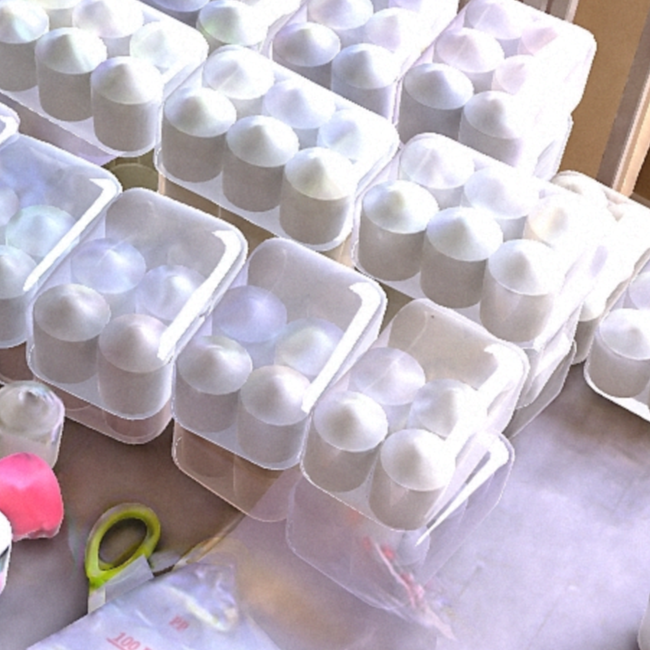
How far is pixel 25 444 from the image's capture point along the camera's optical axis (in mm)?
1030

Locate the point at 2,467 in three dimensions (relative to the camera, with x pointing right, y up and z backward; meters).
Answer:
(-0.162, -0.072, -1.019)

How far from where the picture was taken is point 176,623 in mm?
991

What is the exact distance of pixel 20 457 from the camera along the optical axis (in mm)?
1027

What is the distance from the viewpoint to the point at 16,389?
104.2 cm

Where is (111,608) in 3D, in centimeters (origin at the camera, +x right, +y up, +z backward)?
(-10.4, -13.9, -99.3)

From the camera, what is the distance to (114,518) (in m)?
1.04

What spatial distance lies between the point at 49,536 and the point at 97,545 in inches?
1.06

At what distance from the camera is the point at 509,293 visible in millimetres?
1008

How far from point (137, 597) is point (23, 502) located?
2.97 inches

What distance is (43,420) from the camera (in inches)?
40.67

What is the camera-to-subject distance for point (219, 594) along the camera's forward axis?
1003 millimetres

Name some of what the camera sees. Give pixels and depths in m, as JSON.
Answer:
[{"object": "candle pack", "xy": [522, 280], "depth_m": 1.007}, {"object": "green handled scissors", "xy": [98, 528], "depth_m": 1.031}]
